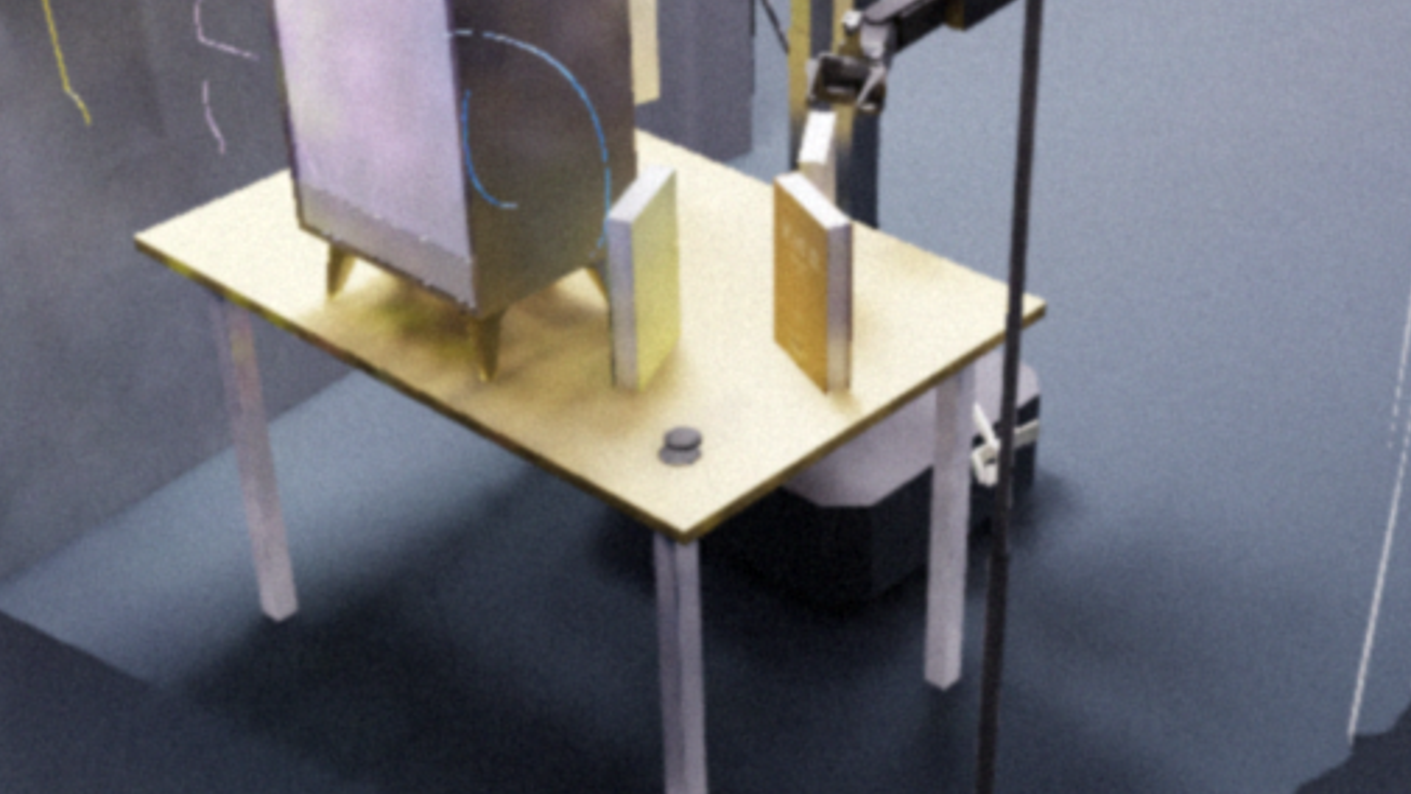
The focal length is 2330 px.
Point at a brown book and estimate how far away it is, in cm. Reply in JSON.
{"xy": [817, 258], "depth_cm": 323.1}
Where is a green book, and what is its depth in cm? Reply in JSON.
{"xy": [644, 205], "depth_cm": 322.2}
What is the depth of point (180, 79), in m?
4.104
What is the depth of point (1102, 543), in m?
4.336
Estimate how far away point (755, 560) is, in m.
4.196
